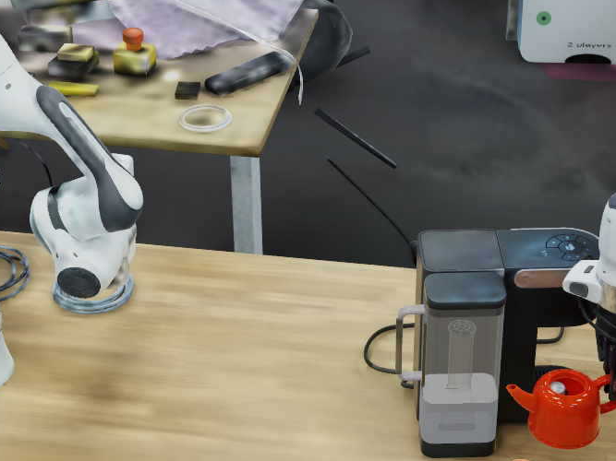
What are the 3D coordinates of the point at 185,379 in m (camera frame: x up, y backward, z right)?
(-0.256, -2.607, -0.211)

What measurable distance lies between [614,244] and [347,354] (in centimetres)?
66.3

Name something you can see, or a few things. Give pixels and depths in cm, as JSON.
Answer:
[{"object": "grey box", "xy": [39, 42], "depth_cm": 350.3}, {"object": "dark case", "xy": [247, 72], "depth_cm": 335.0}, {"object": "clear water tank", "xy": [444, 408], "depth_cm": 237.0}, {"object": "dark cable coil", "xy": [2, 254], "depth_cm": 293.3}, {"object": "red kettle", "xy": [577, 422], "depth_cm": 228.0}, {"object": "water tank lid", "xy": [441, 284], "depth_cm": 230.0}]

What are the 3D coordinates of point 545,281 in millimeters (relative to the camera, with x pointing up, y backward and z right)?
(-79, -2342, 366)

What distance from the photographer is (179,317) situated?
2761 mm

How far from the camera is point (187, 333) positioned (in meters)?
2.720

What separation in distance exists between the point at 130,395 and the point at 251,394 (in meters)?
0.205

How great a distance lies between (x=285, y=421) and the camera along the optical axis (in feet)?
8.229

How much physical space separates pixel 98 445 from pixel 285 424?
0.307m

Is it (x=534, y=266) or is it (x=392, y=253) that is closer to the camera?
(x=534, y=266)

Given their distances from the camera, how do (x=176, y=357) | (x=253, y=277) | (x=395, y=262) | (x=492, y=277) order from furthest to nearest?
1. (x=395, y=262)
2. (x=253, y=277)
3. (x=176, y=357)
4. (x=492, y=277)

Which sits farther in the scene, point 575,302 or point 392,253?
point 392,253

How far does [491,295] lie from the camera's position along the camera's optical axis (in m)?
2.274

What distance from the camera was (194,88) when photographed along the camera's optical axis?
3.317 metres

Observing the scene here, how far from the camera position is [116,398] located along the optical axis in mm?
2564

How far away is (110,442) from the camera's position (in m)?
2.470

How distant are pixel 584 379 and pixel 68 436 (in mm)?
836

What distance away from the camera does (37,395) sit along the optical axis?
2.573 metres
